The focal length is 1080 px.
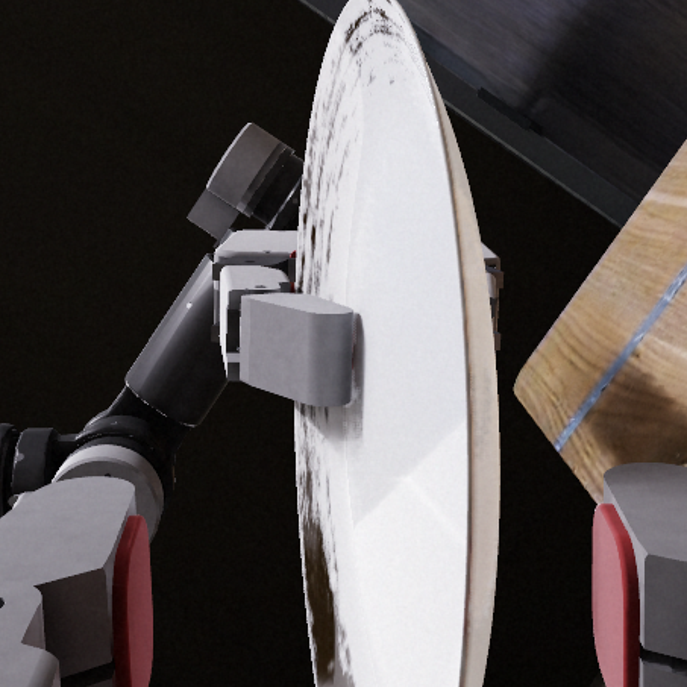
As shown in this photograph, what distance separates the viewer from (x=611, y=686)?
188mm

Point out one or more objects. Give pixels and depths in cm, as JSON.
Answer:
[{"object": "white dish", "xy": [399, 649], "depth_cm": 33.6}]

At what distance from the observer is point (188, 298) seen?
2.555 feet

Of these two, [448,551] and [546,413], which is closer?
[448,551]

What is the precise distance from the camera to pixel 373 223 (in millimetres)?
366

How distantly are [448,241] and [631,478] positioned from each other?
9.2 centimetres

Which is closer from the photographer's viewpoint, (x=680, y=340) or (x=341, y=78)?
(x=341, y=78)

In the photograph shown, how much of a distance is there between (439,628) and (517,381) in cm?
74.6

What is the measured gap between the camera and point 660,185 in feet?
3.226

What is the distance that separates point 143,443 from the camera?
0.747m

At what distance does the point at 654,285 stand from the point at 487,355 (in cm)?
65.3

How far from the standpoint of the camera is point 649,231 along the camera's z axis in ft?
3.061

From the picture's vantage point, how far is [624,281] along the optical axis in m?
0.916

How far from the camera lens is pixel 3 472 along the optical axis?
72.6cm

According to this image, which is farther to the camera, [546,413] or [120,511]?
[546,413]

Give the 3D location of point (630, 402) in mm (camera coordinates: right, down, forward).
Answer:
(198, 40, 751)

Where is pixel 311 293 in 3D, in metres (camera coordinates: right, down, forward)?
(-0.013, -0.021, 0.446)

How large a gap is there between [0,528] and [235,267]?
1.013ft
